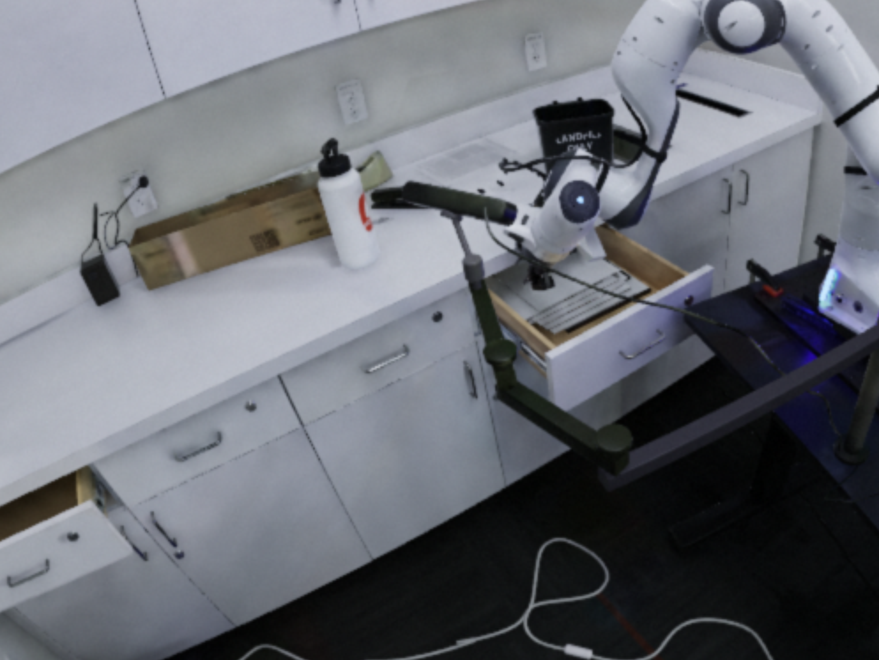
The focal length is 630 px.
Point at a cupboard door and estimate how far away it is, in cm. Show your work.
Location: (400, 434)
Opposite edges: (337, 492), (491, 418)
Size in the image = sqrt((491 - 337)^2 + (492 - 418)^2) = 171 px
Physical size: about 42.1 cm
Depth = focal length * physical size / size in the image = 630 * 42.1 / 171 = 155.1 cm
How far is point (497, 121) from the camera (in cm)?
186.4
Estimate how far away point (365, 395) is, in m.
1.315
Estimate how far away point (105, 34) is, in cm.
96.9
